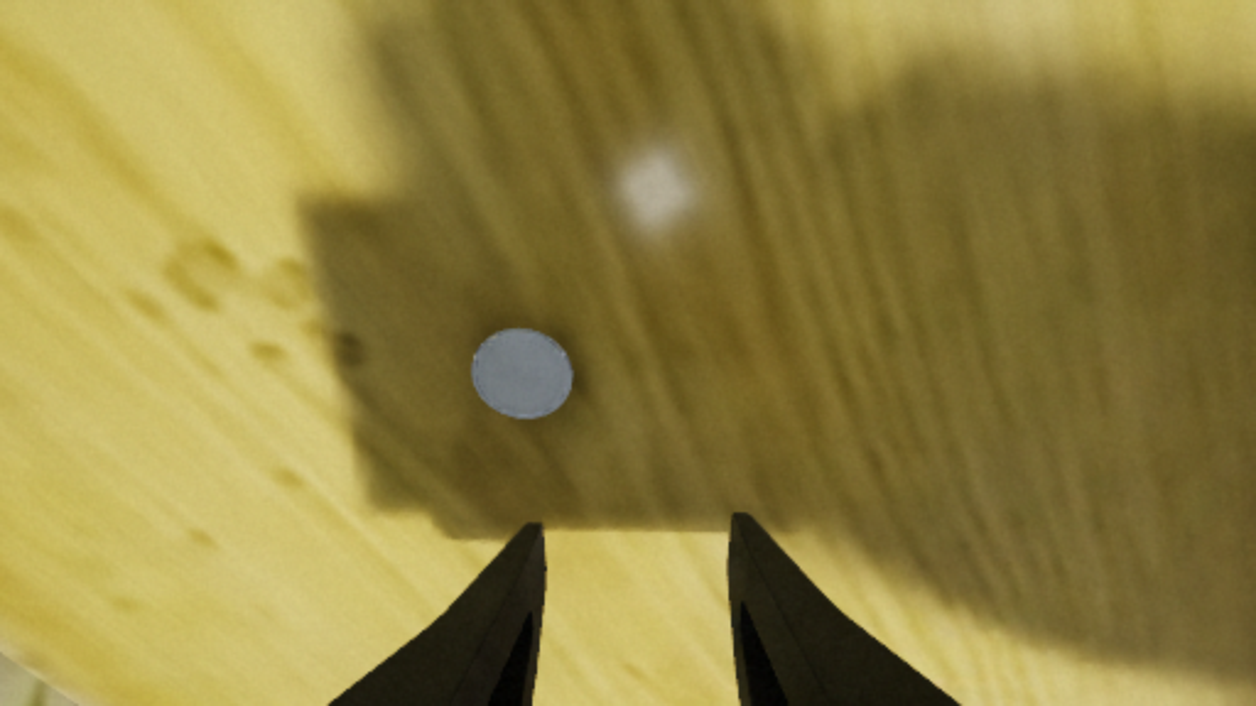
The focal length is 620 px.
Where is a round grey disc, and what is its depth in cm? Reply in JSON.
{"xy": [501, 368], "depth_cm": 12.0}
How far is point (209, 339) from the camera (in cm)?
12.1
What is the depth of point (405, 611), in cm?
15.5
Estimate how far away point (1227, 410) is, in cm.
12.4
